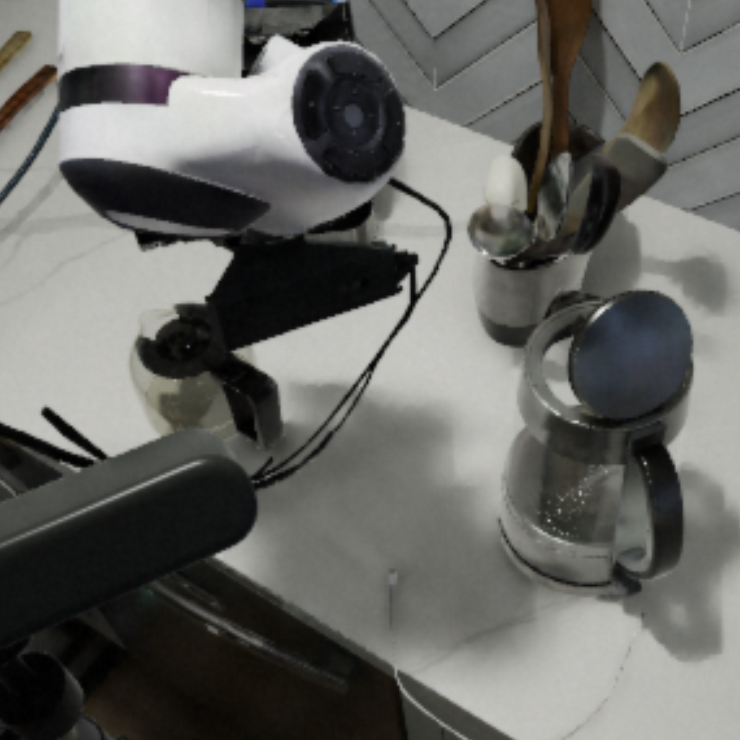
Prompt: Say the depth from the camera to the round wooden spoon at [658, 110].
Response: 0.908 metres

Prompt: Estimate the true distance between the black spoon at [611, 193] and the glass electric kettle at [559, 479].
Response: 0.217 metres

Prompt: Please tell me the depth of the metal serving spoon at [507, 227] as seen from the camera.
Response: 0.900 metres

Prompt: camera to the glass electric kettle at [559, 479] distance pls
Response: 0.798 metres

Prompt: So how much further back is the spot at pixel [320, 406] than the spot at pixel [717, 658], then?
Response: 0.207 metres

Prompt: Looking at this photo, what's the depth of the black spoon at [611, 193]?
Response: 0.779 metres

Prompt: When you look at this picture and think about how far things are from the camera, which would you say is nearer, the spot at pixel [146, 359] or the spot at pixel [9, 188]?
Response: the spot at pixel [146, 359]

